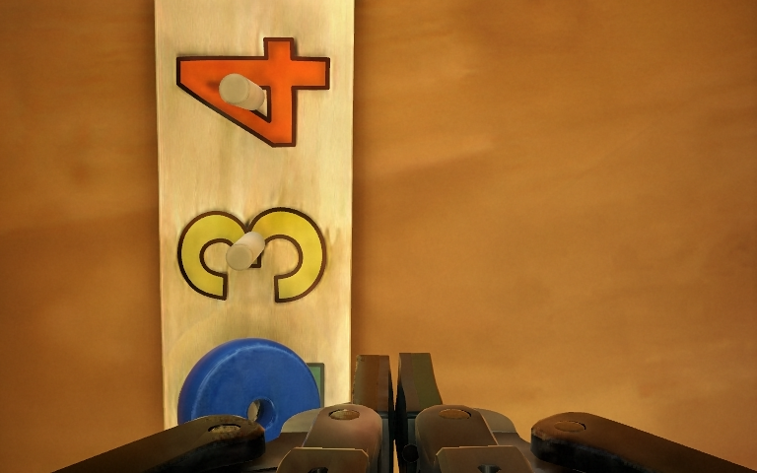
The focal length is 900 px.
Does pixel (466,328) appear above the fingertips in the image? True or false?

true

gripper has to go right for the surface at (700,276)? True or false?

true

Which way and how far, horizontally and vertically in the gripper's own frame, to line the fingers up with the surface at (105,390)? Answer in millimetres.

84 millimetres to the left and 23 millimetres down

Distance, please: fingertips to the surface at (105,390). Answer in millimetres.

114 millimetres

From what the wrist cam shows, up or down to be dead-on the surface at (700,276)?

up

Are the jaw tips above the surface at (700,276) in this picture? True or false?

false

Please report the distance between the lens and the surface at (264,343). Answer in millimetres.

235 millimetres

